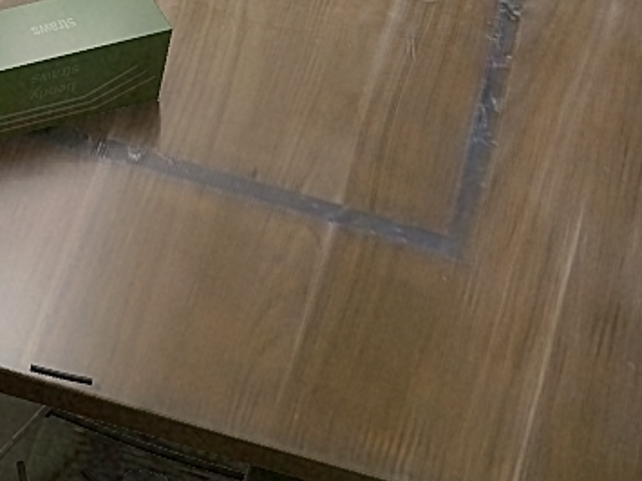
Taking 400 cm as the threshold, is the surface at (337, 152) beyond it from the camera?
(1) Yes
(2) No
(2)
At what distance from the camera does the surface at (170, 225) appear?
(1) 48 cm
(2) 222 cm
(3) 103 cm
(2)
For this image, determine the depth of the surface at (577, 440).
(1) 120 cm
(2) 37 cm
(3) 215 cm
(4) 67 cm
(3)
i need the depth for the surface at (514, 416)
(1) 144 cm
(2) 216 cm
(2)
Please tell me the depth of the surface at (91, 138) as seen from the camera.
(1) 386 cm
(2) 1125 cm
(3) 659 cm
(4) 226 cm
(4)
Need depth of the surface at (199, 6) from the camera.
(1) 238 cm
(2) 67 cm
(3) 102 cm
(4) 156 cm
(1)
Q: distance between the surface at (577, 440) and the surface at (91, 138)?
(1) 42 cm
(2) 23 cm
(1)
